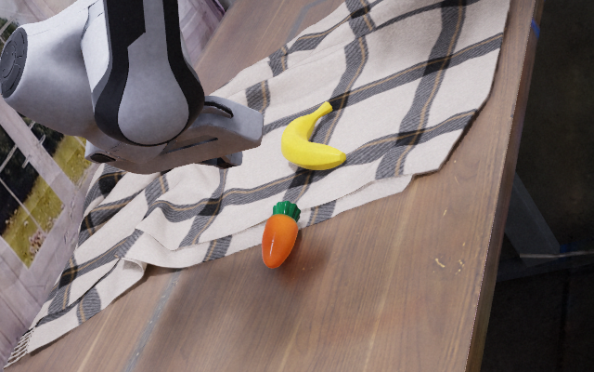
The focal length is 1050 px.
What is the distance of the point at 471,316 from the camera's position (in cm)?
95.7

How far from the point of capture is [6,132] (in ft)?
5.195

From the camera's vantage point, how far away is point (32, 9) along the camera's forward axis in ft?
5.604

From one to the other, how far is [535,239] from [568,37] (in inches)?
18.98

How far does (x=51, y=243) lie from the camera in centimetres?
160.5

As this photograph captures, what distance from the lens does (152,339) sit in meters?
1.261

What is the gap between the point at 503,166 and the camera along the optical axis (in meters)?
1.124

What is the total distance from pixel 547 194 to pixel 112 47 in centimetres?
157.9

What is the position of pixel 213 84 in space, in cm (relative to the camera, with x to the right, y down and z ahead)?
(-14.7, -18.0, 186.0)

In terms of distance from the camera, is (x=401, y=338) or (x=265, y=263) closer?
(x=401, y=338)

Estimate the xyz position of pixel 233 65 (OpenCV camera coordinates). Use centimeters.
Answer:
(-11.4, -21.5, 187.9)

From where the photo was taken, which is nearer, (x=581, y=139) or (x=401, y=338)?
(x=401, y=338)

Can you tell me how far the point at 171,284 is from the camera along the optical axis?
134.8 centimetres

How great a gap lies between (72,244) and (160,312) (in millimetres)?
391

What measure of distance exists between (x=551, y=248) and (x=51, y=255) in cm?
117.8

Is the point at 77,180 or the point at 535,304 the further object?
the point at 535,304

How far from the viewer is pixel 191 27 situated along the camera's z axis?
6.702 ft
